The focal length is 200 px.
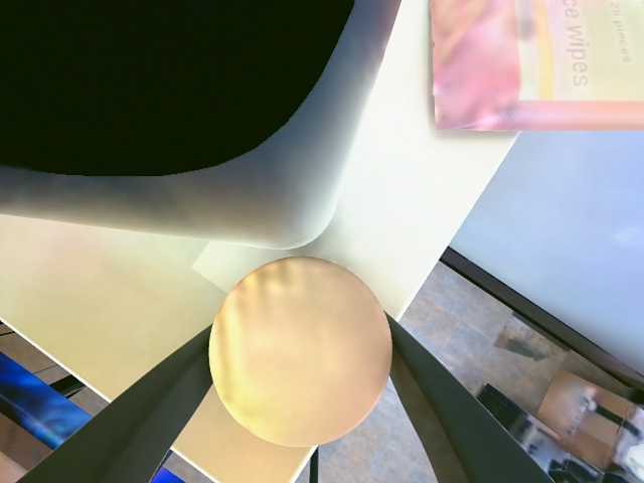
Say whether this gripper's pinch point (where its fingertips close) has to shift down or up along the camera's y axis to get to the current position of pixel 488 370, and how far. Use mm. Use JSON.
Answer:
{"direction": "down", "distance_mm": 576}

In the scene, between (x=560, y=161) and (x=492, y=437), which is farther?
(x=560, y=161)

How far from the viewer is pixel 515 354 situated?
0.98 metres

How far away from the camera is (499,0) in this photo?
0.373 ft

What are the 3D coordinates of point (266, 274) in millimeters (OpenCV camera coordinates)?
(-22, 13, 81)

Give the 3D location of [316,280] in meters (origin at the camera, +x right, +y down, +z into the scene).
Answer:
(-0.002, 0.015, 0.081)

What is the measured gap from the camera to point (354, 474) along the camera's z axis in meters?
0.94

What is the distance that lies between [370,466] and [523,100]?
1.39m

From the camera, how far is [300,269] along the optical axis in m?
0.08

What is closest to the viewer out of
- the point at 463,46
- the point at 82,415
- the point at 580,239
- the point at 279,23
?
the point at 279,23

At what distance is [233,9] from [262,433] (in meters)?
0.14

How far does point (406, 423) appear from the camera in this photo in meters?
0.95

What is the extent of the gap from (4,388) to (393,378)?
0.36 meters

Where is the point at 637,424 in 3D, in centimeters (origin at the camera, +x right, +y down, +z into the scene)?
(114.5, 66.3, 73.9)

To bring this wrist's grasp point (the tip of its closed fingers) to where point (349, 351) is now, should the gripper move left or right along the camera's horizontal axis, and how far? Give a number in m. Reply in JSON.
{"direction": "right", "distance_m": 0.019}

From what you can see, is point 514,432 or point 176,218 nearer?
point 176,218

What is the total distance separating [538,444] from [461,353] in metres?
0.34

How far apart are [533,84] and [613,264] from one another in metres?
0.60

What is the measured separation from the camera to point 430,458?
61 millimetres

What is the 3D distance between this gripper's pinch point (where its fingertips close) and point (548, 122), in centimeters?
17.6

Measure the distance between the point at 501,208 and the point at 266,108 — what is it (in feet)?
2.08

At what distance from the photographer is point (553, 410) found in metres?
0.91

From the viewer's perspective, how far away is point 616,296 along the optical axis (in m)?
0.51

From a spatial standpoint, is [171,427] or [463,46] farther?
[463,46]

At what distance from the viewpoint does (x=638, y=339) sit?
613 millimetres

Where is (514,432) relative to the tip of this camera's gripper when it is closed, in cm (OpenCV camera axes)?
(74.1, 68.5, 66.6)

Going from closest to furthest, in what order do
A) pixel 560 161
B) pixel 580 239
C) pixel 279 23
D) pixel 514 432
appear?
pixel 279 23 → pixel 560 161 → pixel 580 239 → pixel 514 432
